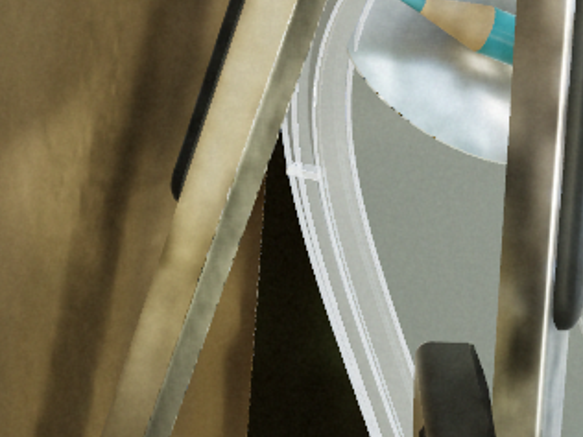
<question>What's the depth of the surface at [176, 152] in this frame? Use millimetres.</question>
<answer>282 mm</answer>
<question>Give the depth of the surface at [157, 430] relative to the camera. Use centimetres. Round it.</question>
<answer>22 cm</answer>
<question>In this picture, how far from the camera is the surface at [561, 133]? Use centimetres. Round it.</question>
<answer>17 cm</answer>
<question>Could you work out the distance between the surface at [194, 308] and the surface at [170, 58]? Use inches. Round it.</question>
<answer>3 in</answer>
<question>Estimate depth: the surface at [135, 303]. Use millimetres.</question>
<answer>279 mm</answer>
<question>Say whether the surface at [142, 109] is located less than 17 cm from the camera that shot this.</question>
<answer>no</answer>
